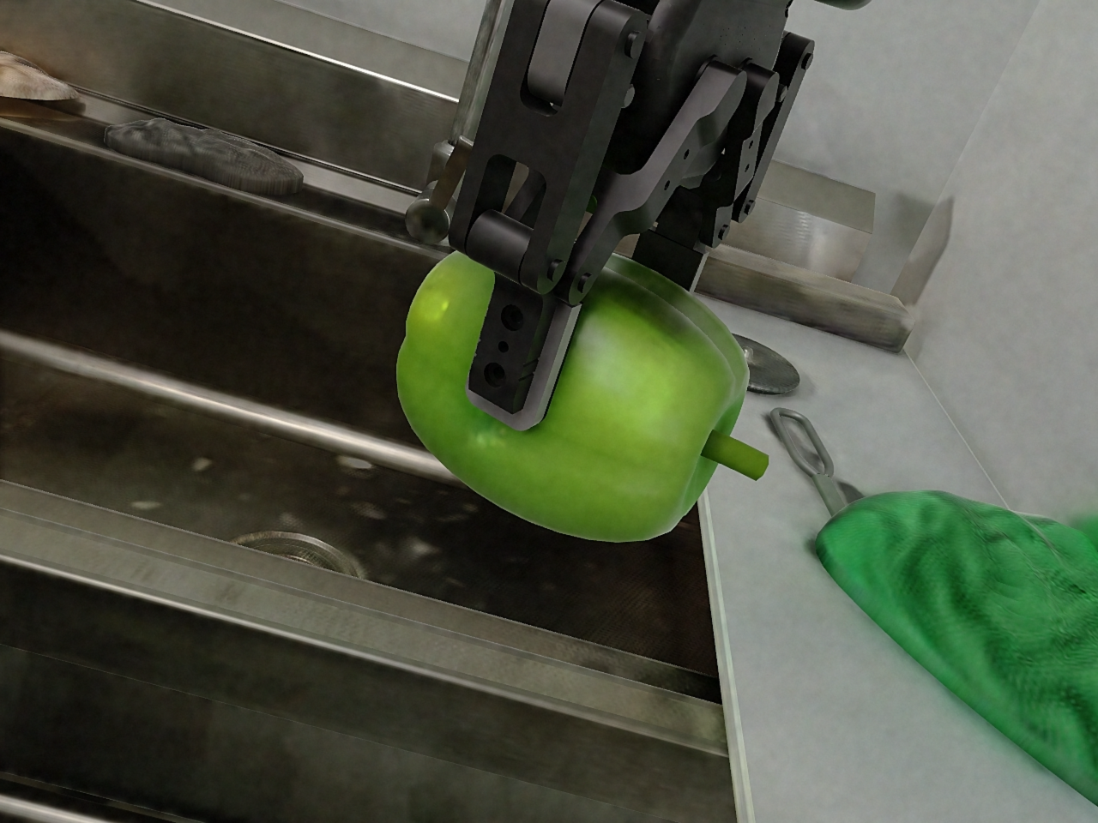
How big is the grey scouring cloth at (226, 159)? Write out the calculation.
Real span ≈ 16.3 cm
Endpoints: (113, 125), (302, 183)
Span in the image = √((302 - 113)² + (183 - 125)²) = 198 px
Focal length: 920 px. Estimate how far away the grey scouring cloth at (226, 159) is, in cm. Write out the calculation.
Depth = focal length · real span / span in the image = 920 · 16.3 / 198 = 75.7 cm
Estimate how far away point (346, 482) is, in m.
0.834
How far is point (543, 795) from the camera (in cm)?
47.8
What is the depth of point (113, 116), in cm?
83.1
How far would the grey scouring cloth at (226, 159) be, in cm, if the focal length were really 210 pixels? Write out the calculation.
Depth = focal length · real span / span in the image = 210 · 16.3 / 198 = 17.3 cm
